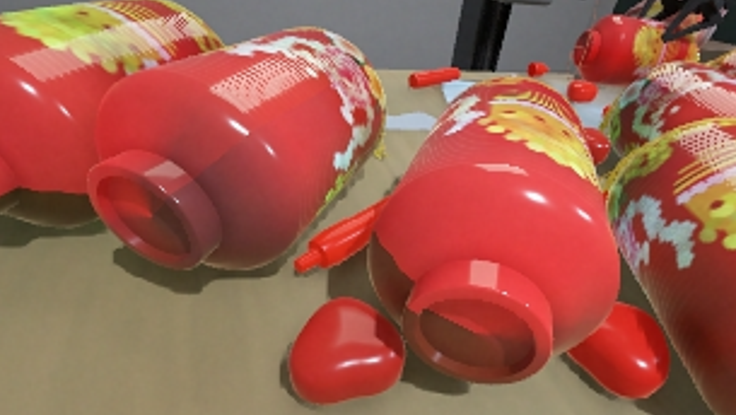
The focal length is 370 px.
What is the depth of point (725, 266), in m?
0.159
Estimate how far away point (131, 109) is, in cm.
15.3
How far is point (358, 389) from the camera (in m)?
0.156
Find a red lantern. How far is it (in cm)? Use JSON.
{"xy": [510, 213], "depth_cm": 12.5}
